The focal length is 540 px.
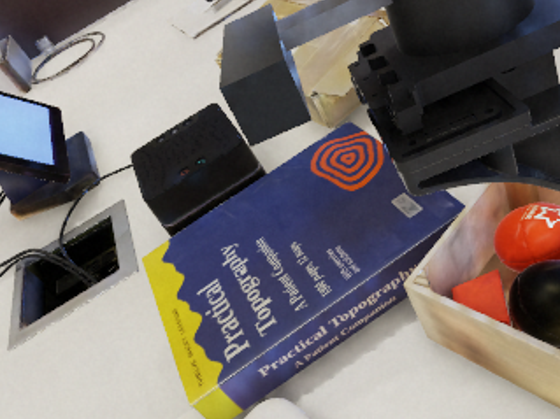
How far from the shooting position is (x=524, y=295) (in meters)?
0.318

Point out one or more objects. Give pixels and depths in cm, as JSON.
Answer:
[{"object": "black tablet", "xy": [65, 167], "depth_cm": 71.3}]

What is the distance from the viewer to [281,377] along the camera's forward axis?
1.314 feet

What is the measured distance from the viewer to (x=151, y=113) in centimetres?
86.8

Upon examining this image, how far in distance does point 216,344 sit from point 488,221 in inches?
8.53

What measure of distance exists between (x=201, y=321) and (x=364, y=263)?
0.136 meters

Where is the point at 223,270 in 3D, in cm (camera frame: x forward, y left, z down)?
(45.5, 4.7, 5.1)

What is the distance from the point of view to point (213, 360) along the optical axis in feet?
1.293

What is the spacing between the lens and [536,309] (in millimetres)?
309

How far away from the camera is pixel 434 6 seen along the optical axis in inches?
7.86

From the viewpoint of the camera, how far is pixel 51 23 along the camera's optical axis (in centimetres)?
142.5

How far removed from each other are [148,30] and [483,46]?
1109 mm

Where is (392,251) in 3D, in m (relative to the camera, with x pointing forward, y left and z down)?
(0.391, -0.081, 0.031)

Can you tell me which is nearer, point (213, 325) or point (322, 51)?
point (213, 325)

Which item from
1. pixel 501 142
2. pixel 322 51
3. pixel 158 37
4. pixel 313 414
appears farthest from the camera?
pixel 158 37

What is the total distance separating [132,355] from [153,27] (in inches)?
35.07

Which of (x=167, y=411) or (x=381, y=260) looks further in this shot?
(x=167, y=411)

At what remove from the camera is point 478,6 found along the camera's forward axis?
0.197m
